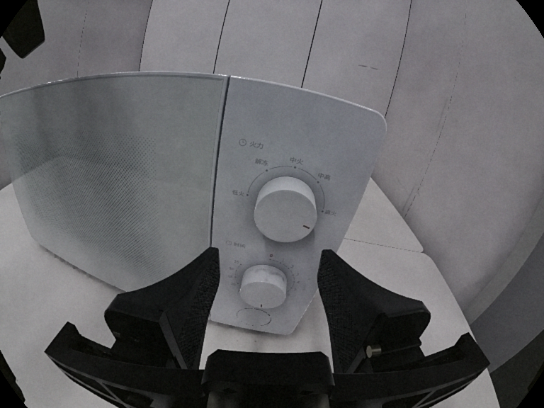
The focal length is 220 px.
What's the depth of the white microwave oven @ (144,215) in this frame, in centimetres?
15.6 cm from the camera.

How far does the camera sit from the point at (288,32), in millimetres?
744 mm or so.

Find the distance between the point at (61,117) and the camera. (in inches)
4.6 in, roughly.

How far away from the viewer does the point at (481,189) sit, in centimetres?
About 31.9 cm.

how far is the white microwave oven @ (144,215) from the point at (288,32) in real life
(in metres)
Close to 0.970 m.

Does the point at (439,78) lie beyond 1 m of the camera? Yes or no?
No.

